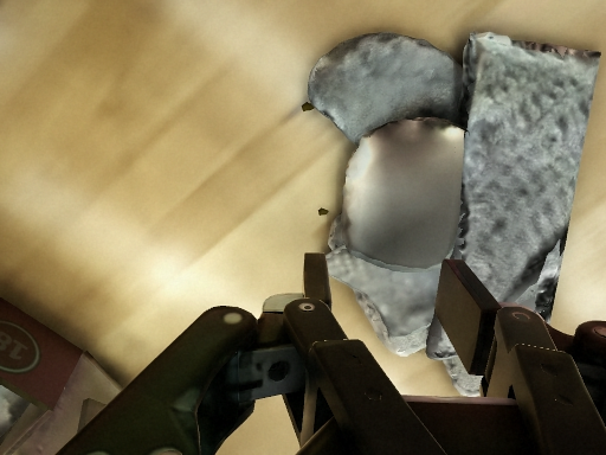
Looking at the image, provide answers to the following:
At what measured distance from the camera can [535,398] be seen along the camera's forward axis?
8.4 centimetres

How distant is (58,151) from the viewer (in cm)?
21.1

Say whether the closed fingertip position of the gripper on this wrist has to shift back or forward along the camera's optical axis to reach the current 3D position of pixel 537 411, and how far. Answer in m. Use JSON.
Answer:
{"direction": "back", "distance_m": 0.088}

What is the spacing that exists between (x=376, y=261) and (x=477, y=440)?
0.143 meters

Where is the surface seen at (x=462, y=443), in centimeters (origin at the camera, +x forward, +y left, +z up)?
(8.4, -2.8, -3.8)

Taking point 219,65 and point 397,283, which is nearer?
point 219,65

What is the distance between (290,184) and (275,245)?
0.033 m

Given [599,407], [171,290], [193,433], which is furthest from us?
[171,290]

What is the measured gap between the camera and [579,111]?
198 mm

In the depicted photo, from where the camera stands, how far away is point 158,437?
0.078 metres

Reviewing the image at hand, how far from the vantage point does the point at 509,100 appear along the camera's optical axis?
0.193 metres

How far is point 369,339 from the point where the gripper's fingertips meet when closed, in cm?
9.9

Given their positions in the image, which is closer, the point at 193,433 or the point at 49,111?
the point at 193,433

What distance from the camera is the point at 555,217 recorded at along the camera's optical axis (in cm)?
21.8

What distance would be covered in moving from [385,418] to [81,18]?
0.615 ft

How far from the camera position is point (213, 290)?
244mm

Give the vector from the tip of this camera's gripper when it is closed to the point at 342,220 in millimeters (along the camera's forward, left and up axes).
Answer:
(50, 8, 22)

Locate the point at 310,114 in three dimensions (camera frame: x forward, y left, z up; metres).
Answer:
(0.205, -0.003, 0.049)

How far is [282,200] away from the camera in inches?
8.76

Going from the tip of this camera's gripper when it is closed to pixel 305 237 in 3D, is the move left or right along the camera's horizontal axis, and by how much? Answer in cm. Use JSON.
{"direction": "left", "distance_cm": 2.5}

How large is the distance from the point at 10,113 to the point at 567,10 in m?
0.233

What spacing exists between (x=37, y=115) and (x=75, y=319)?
0.352ft

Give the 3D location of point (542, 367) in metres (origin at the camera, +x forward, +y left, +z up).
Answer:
(0.094, -0.047, -0.028)

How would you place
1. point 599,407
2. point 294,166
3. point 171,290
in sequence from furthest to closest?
point 171,290 > point 294,166 > point 599,407

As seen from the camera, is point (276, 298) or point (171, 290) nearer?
point (276, 298)

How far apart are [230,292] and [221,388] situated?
0.441 feet

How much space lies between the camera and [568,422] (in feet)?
0.259
